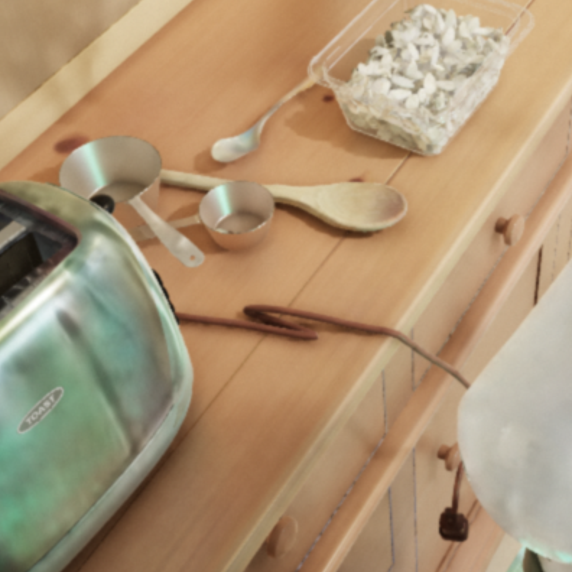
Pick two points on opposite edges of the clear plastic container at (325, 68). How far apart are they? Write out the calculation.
Real span ≈ 13.5 cm
Opposite edges: (365, 7), (481, 103)
Span in pixels = √((481 - 365)² + (103 - 7)²) = 151 px
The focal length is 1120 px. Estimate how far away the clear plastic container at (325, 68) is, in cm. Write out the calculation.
Distance = focal length · real span / span in pixels = 1120 · 13.5 / 151 = 100.1 cm
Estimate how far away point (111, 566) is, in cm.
72.0
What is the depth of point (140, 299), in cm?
69.9
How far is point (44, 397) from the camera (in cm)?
64.0
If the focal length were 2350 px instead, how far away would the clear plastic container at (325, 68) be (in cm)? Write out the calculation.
Distance = focal length · real span / span in pixels = 2350 · 13.5 / 151 = 210.1 cm
